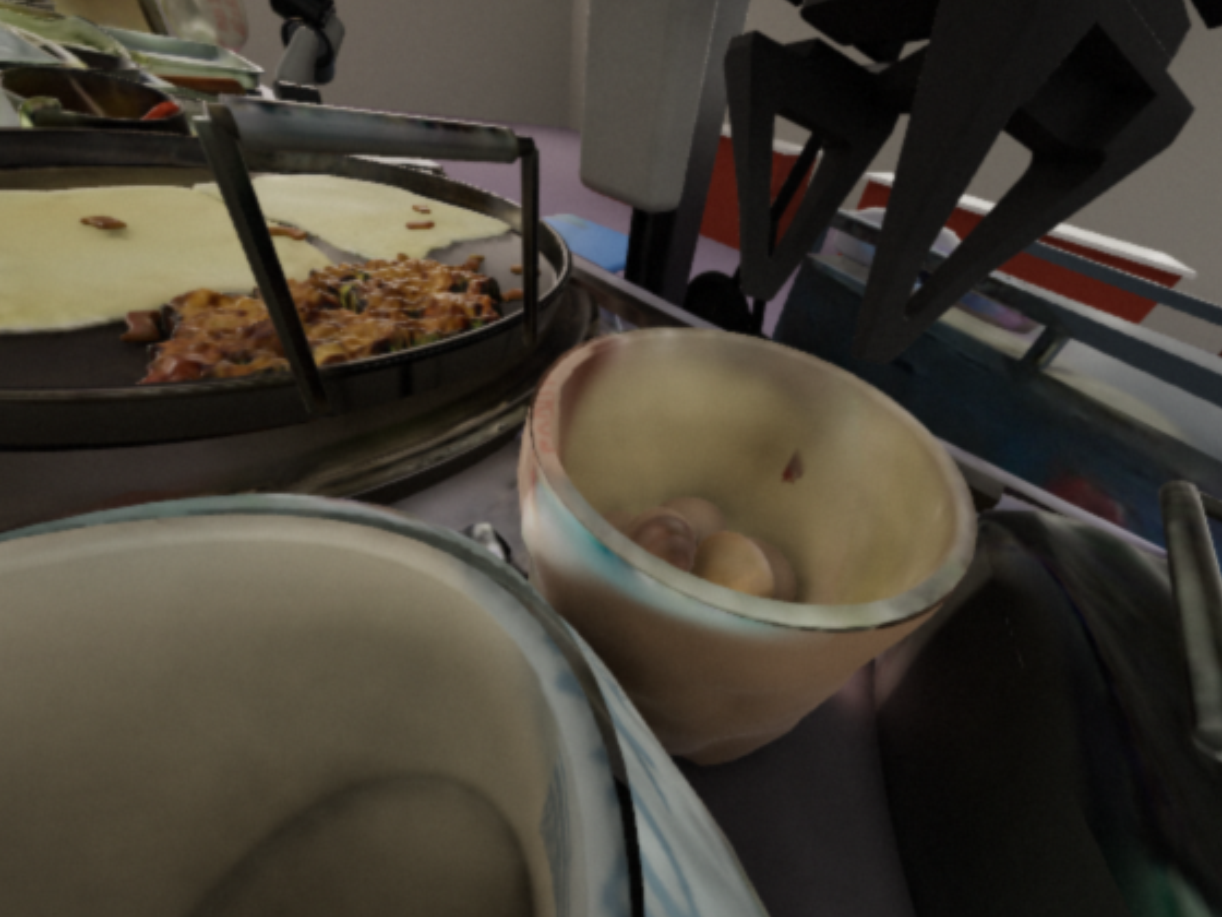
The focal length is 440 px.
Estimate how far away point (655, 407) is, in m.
0.272
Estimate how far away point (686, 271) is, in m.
0.939
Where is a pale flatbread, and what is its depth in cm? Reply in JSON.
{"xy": [293, 204], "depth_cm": 50.1}
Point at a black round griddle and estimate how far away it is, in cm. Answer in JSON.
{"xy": [25, 370], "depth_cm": 25.6}
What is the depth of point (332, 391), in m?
0.273
